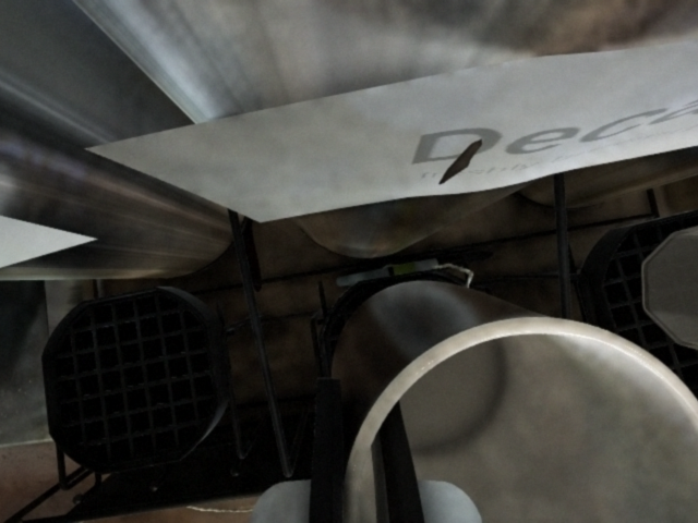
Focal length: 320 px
Ranking the drip tray grid @ x=179, y=447 and the black rack @ x=226, y=466 by depth, the farther comes out as the black rack.
The depth of pixel x=481, y=229 is 305 millimetres.
Looking through the camera, pixel x=639, y=100 is about 33 millimetres away.
